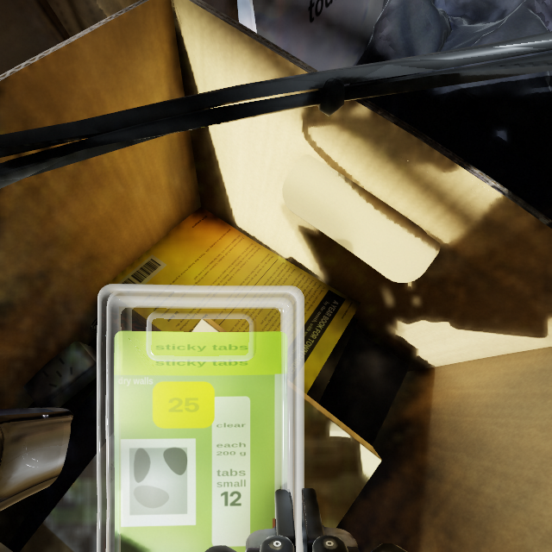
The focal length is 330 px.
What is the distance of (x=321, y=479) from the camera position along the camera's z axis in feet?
0.73

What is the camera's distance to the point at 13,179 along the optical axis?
0.08m

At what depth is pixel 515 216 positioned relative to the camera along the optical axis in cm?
16.1

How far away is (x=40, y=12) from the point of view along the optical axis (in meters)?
0.18

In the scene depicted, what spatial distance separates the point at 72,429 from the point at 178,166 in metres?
0.25

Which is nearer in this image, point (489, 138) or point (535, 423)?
point (535, 423)

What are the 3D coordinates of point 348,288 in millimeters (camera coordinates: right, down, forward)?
(70, 12, 318)

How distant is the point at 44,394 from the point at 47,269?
131 mm

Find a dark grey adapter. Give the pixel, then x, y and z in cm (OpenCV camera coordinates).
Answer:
[59, 382], at (-19.3, 9.5, 29.0)

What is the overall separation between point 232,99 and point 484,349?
262 millimetres

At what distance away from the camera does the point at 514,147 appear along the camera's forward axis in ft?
1.13

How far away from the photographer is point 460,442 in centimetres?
23.1

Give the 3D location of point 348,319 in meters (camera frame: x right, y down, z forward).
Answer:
(0.069, 0.042, 0.310)

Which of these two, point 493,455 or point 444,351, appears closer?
point 493,455

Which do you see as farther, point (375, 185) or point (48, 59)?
point (375, 185)

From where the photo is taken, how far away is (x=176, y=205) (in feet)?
1.06

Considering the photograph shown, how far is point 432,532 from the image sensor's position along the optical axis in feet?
0.67

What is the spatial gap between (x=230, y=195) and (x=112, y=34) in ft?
0.52
